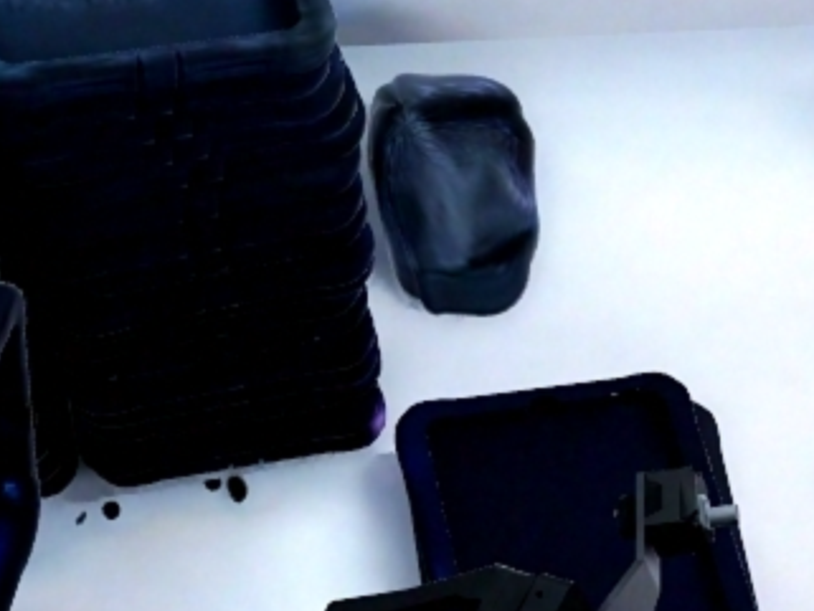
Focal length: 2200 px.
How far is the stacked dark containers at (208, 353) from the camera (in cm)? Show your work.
Real span ≈ 15.8 cm
Edge pixels: (45, 340), (372, 367)
Span in the image = √((372 − 45)² + (367 − 340)²) = 328 px
Depth = focal length × real span ÷ span in the image = 2200 × 15.8 ÷ 328 = 106.0 cm
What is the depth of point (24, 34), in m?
0.865
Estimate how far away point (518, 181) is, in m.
1.176
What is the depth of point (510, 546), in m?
1.042
